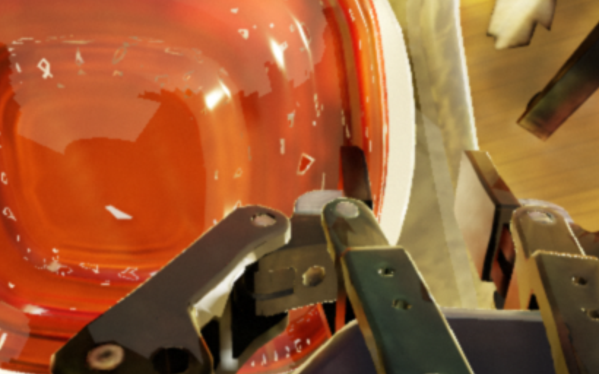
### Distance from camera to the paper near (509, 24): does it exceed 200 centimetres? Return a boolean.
false

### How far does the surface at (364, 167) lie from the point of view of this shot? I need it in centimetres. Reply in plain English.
The surface at (364, 167) lies at roughly 14.9 centimetres from the camera.

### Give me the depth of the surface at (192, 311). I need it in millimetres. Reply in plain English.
The depth of the surface at (192, 311) is 93 millimetres.

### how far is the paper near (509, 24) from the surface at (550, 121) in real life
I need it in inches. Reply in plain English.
Straight-line distance, the surface at (550, 121) to the paper near (509, 24): 8.1 inches.

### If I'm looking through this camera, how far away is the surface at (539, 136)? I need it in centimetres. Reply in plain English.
The camera is separated from the surface at (539, 136) by 110.5 centimetres.

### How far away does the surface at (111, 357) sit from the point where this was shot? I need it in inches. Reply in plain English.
From the lens, the surface at (111, 357) is about 3.2 inches away.

